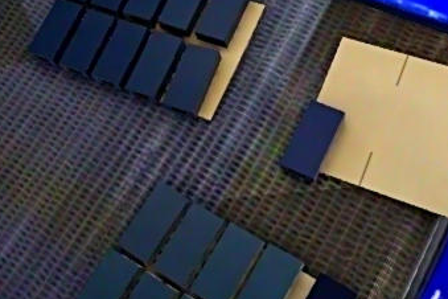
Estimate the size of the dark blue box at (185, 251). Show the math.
Actual span ~ 15.3 cm
Edge pixels: (169, 278), (210, 211)
Span in pixels = sqrt((210 - 169)**2 + (278 - 211)**2) = 79 px
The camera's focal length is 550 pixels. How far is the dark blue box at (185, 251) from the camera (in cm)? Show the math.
Depth = focal length * actual span / span in pixels = 550 * 15.3 / 79 = 106.5 cm
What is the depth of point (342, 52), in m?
1.194
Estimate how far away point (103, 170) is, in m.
1.216
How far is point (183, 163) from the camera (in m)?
1.187
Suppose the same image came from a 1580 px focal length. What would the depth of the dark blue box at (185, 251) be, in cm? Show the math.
Depth = focal length * actual span / span in pixels = 1580 * 15.3 / 79 = 306.0 cm
